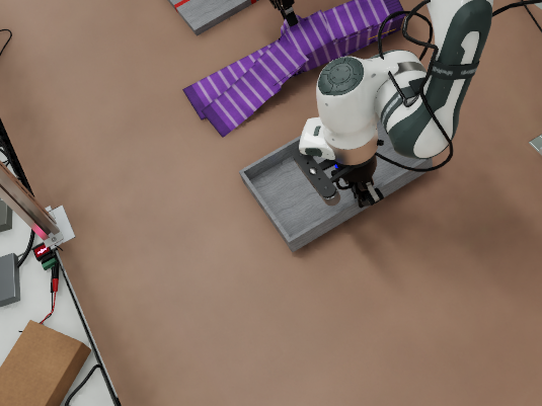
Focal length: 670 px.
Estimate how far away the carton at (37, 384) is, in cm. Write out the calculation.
Physical size ~ 13.7 cm
Opposite edges: (2, 364), (63, 399)
Size in the image = sqrt((63 - 2)**2 + (399 - 364)**2) = 70 px
Depth = focal length * physical size / size in the image = 670 * 13.7 / 70 = 131.1 cm
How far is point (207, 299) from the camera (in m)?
1.289
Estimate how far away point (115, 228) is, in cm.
141.6
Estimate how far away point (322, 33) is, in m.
1.465
